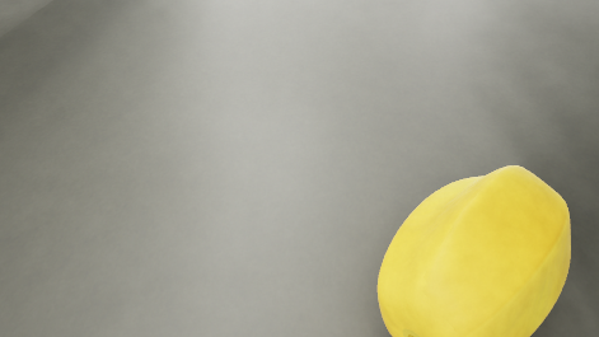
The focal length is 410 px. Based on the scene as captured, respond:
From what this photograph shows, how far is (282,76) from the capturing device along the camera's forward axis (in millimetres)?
300

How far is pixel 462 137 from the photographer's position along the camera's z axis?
23.9cm

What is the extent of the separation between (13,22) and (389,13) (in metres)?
0.365

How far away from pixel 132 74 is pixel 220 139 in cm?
11.6

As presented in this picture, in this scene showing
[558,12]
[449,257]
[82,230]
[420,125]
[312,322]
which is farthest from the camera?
[558,12]

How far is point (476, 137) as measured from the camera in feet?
0.782

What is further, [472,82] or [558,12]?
[558,12]

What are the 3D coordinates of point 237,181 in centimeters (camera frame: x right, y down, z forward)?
(-3.3, 0.7, 21.9)

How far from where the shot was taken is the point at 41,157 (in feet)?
0.792

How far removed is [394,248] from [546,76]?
220mm

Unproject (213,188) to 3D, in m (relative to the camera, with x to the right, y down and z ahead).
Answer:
(-0.046, 0.011, 0.216)

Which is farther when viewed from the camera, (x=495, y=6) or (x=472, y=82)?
(x=495, y=6)

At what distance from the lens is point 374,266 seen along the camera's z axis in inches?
6.94

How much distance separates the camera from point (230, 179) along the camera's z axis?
22.0 centimetres

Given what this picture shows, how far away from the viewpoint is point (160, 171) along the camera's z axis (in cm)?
22.8

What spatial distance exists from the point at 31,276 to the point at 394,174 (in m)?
0.178

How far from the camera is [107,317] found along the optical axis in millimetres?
164
